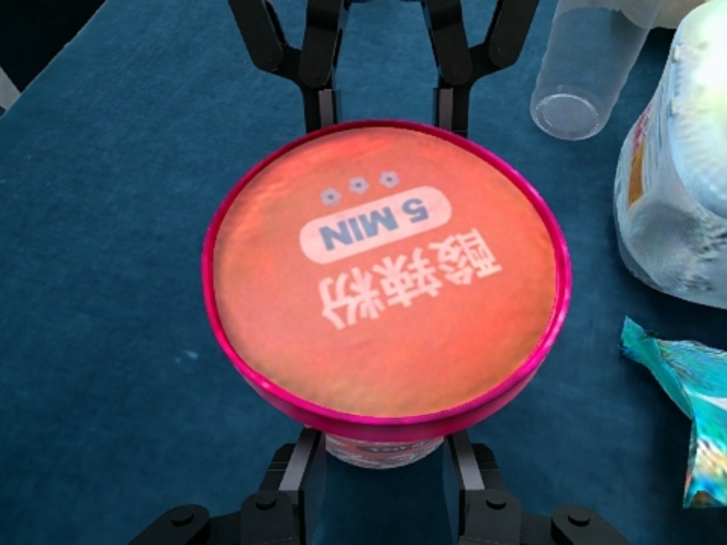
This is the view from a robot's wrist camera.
> Tell me by how much the clear bottle near x=580, y=109 is farther from the camera than the white container near x=680, y=167. In inches, please. Leave out the unit.
4.6
> From the camera, how far is pixel x=386, y=277 (inches)? Leave out the unit.
6.9
> How far from the camera would you say pixel x=474, y=64 is (inches)? Leave out the unit.
8.5
> depth of pixel x=364, y=421
In inches, please. Leave out the unit.
5.7
> Depth check: is pixel x=424, y=385 in front of pixel x=552, y=238 from the camera's point of view?
yes
